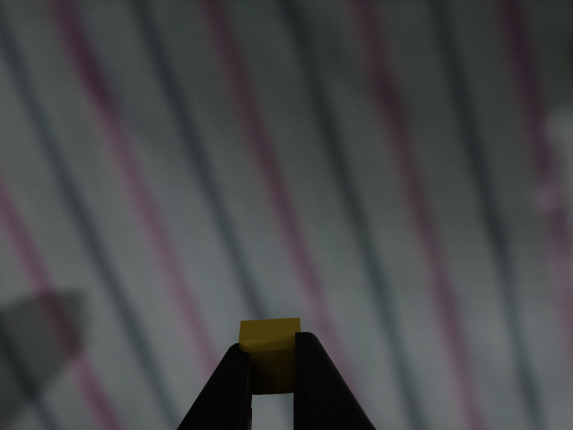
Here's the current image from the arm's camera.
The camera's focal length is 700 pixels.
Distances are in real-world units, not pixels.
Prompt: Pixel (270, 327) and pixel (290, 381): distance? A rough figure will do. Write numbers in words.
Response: One centimetre.

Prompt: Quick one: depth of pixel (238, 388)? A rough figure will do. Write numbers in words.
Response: Ten centimetres.

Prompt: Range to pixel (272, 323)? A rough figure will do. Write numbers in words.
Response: Eleven centimetres.

